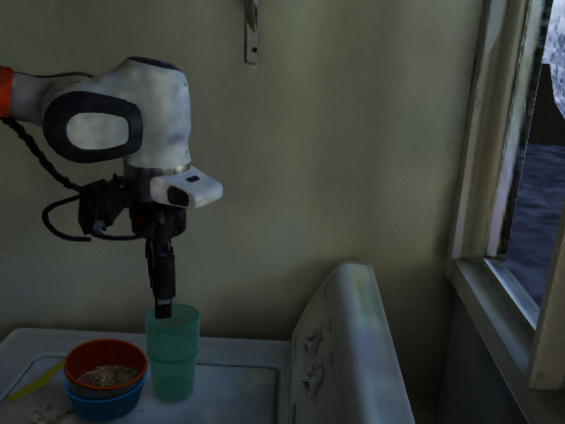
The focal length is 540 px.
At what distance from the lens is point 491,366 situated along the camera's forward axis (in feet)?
2.854

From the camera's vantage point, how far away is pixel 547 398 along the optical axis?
663 millimetres

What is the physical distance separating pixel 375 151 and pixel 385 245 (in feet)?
0.629

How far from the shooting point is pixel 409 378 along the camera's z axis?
45.61 inches

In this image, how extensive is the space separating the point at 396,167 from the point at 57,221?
66.2 cm

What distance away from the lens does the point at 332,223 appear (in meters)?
1.047

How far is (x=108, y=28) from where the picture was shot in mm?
945

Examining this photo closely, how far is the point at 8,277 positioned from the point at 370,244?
0.730 metres

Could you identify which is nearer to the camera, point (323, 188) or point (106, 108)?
point (106, 108)

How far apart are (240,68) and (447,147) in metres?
0.404

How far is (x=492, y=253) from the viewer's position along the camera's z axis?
1019 millimetres

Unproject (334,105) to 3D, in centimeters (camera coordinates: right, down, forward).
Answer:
(9.5, -19.2, 97.1)

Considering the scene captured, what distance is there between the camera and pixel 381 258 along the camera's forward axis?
1067mm

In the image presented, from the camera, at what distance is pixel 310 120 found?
98.2 cm

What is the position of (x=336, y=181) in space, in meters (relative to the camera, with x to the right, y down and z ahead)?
(0.103, -0.059, 1.018)

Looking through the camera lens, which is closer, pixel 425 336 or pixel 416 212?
pixel 416 212

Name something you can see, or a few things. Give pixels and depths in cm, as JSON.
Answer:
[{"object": "yellow plastic knife", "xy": [23, 393], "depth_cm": 89.4}, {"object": "orange bowl", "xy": [95, 352], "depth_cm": 89.9}, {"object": "green plastic cup", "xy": [174, 370], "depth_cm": 85.8}]

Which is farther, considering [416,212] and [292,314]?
[292,314]
